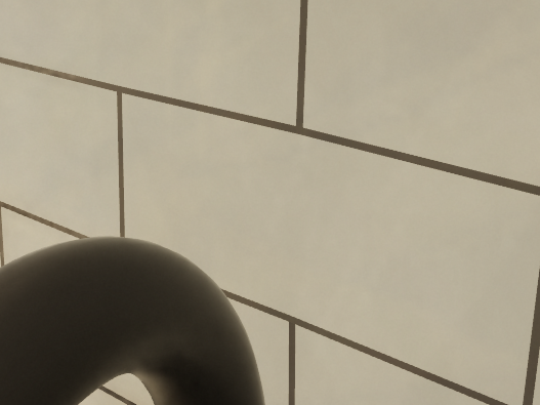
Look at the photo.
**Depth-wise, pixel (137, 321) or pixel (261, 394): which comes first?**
pixel (137, 321)

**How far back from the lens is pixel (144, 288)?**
approximately 0.107 metres

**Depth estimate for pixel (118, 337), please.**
approximately 0.101 metres

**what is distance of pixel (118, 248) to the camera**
approximately 0.109 metres

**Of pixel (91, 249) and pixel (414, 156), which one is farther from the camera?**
pixel (414, 156)

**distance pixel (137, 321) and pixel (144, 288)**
approximately 0.004 metres

